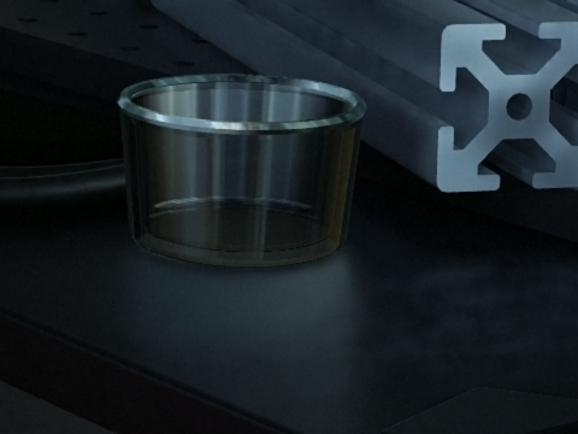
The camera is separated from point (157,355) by 63 cm.
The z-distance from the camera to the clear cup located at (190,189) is 69 cm.
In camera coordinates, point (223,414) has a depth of 60 cm.
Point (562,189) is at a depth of 73 cm.
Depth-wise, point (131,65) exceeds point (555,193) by 13 cm.
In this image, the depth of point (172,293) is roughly 67 cm.
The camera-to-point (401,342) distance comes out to 64 cm.
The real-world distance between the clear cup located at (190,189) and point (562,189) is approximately 10 cm.
